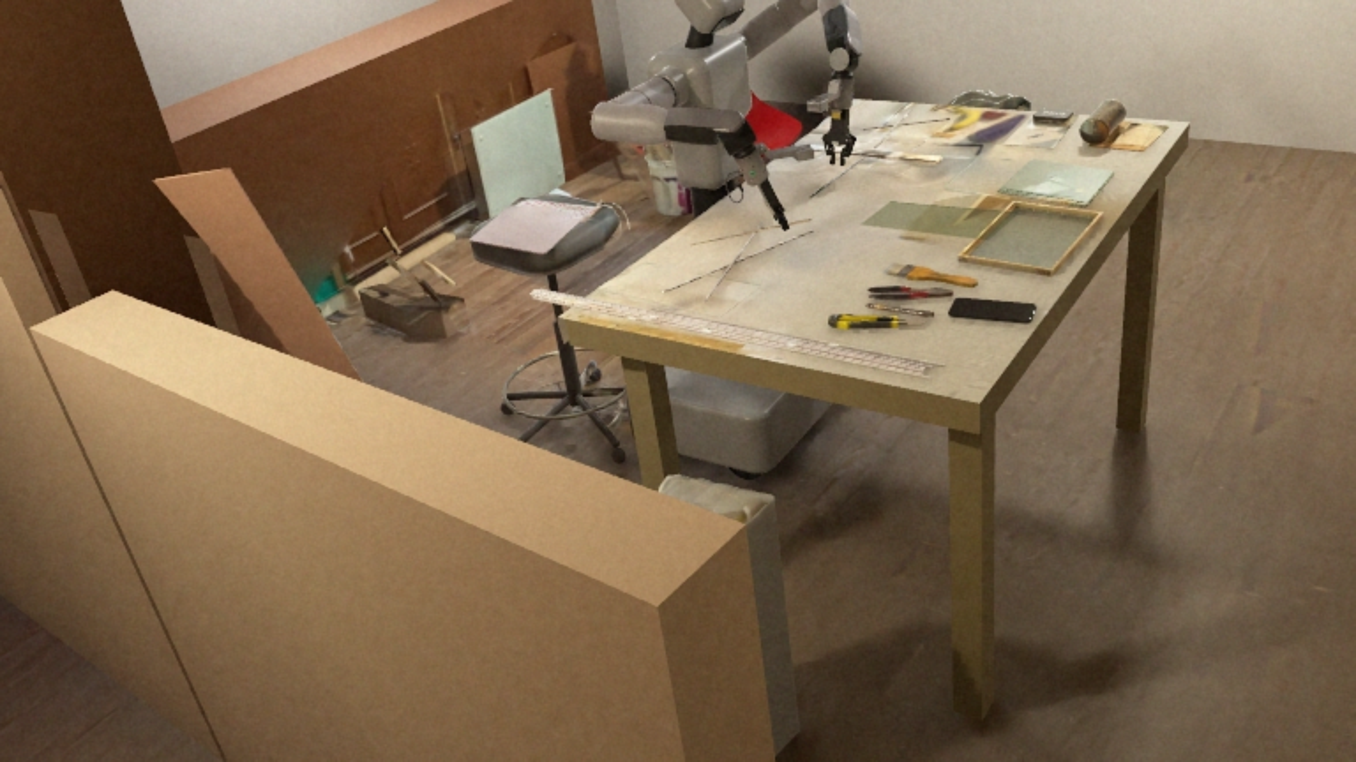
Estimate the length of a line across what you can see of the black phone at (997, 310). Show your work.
True size ≈ 17.0 cm
Edge pixels: (950, 307), (1034, 314)
Size in pixels = √((1034 − 950)² + (314 − 307)²) = 84 px
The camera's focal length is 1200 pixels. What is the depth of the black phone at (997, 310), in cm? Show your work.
Depth = focal length × true size ÷ size in pixels = 1200 × 17.0 ÷ 84 = 242.9 cm
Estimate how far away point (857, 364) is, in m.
2.370
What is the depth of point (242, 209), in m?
2.504
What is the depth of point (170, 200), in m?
2.469
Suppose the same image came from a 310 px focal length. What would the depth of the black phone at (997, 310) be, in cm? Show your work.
Depth = focal length × true size ÷ size in pixels = 310 × 17.0 ÷ 84 = 62.7 cm
